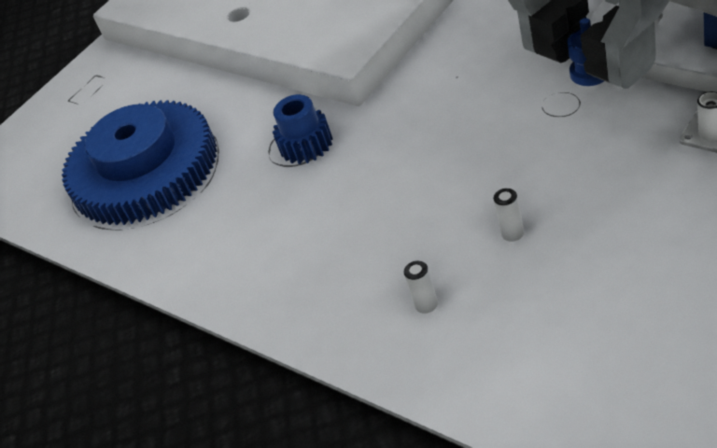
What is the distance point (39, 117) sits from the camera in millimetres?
473

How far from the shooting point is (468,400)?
31.7 cm

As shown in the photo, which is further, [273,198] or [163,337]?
[273,198]

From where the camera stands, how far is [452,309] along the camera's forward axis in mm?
342

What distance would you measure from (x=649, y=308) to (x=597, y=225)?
3.8 cm

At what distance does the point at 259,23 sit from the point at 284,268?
13.0 cm

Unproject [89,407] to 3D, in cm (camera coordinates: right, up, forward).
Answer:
(-8.9, -6.1, 36.1)

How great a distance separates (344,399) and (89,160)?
0.156m

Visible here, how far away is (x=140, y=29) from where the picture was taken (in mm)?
478

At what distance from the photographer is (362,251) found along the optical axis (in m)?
0.369

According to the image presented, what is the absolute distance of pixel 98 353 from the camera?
0.377 metres

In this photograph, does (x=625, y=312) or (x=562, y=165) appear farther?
(x=562, y=165)

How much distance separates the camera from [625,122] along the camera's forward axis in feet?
1.251

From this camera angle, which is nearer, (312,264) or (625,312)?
(625,312)

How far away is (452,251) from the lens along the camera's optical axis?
35.9 centimetres

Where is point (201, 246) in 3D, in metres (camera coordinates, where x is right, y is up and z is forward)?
(-0.056, -0.008, 0.390)

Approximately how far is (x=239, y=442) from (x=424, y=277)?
0.251 ft
